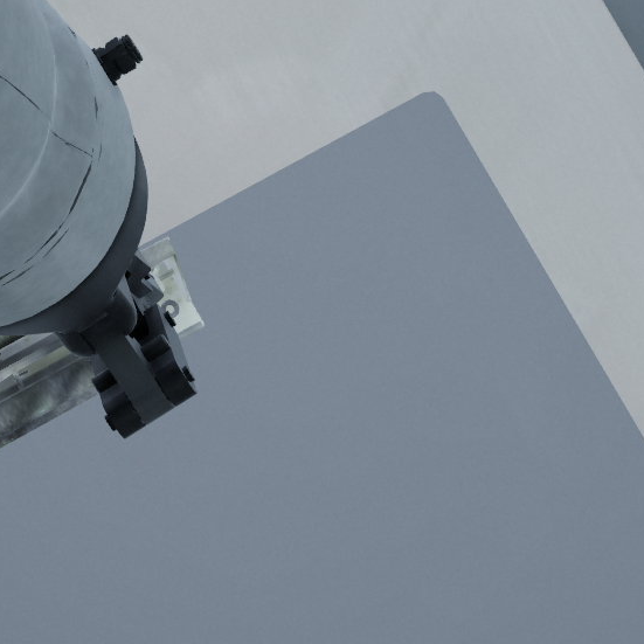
Guess how far pixel [577, 145] is from the lens. Tell me briefly. Its depth is about 1.47 m.
Is pixel [113, 292] nearer than 1.9 m to the camera or not? Yes.
Give me the depth of pixel [41, 9]. Tell me briefly. Close to 1.02 m.
Estimate the camera's range to pixel [559, 257]. Tell me briefly. I'd estimate 1.44 m.
Estimate how far from the lens pixel [562, 43] is. Tell me briefly. Estimated at 1.49 m.
Tell me which of pixel [180, 296] and pixel [628, 115] sits nearer to the lens. Tell me briefly. Pixel [180, 296] is closer to the camera.
Could you work out the distance between pixel [41, 9] and pixel [628, 115]? Tell me briefly. Somewhere around 0.49 m.
